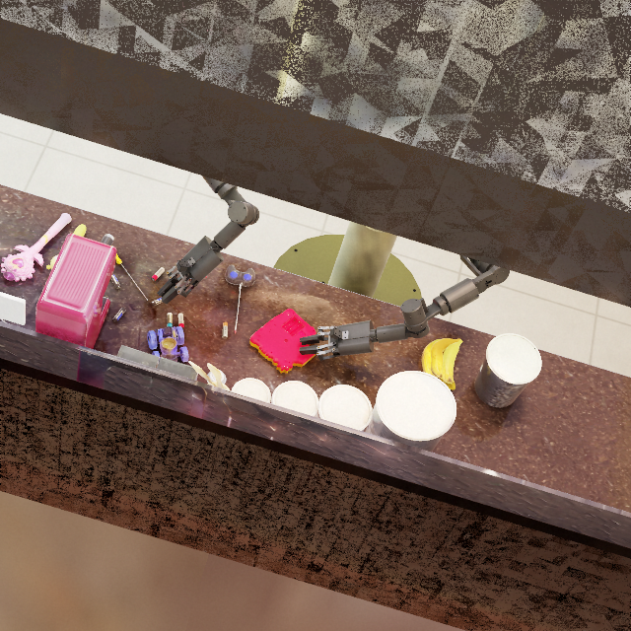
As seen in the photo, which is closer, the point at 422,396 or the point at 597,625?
the point at 422,396

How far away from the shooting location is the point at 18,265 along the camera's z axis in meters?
3.710

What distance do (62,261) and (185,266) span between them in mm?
366

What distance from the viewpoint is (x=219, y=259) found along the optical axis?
3612 mm

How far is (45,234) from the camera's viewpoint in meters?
3.800

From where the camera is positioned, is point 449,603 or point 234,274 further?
point 449,603

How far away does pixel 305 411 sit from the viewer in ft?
11.594

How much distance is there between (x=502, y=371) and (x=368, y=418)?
424 millimetres

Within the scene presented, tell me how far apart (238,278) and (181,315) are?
0.216 m

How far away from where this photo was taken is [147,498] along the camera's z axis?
406.4 cm

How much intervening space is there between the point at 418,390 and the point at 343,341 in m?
0.291

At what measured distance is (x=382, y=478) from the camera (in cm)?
363.7

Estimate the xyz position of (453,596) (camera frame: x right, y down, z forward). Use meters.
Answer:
(0.439, 0.899, 4.130)

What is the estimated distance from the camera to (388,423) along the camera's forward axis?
11.271 ft

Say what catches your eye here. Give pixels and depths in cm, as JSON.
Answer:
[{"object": "red coffee machine", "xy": [75, 265], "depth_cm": 342.2}, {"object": "red toy", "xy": [279, 342], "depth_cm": 374.6}, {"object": "blue toy car", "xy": [166, 338], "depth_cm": 365.8}, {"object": "dark grey controller", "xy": [242, 276], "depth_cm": 385.6}, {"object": "large black canister", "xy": [422, 395], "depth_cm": 350.0}]

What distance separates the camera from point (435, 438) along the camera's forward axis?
3.438 metres

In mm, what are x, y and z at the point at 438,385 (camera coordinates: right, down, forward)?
(335, 192, 3526)

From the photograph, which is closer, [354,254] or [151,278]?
[151,278]
